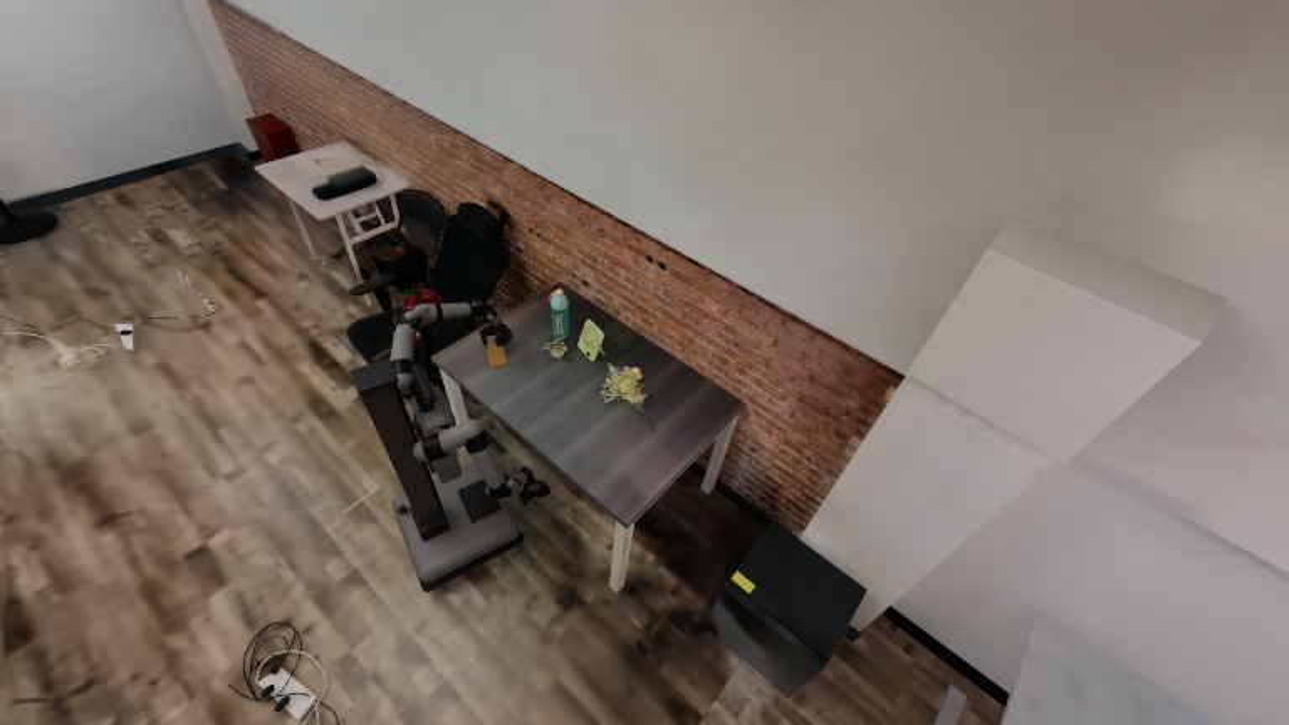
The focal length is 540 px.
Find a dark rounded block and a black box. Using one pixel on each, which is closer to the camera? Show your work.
Dark rounded block: pixel (354, 185), depth ≈ 334.8 cm
Black box: pixel (772, 606), depth ≈ 211.1 cm
Comparison: 211.1 < 334.8
Closer to the camera: black box
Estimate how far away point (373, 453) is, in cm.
297.3
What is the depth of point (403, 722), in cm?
215.8
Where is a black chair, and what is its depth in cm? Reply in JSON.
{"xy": [418, 232], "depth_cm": 347.1}
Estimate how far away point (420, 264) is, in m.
3.388
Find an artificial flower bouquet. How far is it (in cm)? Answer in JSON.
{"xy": [630, 380], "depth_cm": 236.1}
